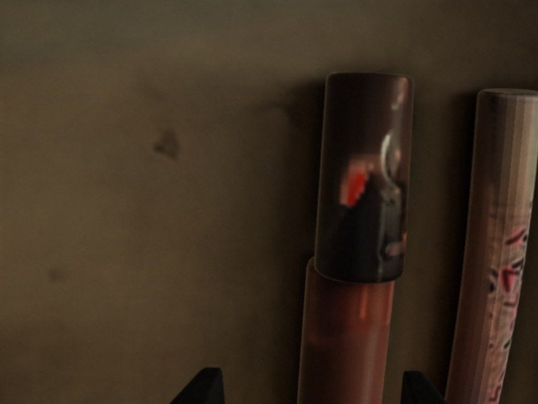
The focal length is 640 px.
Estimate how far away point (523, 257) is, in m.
0.145
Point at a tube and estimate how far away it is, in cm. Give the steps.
Pixel: (492, 327)
Endpoints: (465, 244), (526, 250)
Apparent size = sqrt((526 - 465)**2 + (250 - 244)**2) = 61 px
True size ~ 1.3 cm
Depth = focal length * true size / apparent size = 640 * 1.3 / 61 = 13.6 cm
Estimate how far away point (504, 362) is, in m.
0.151
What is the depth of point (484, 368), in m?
0.149
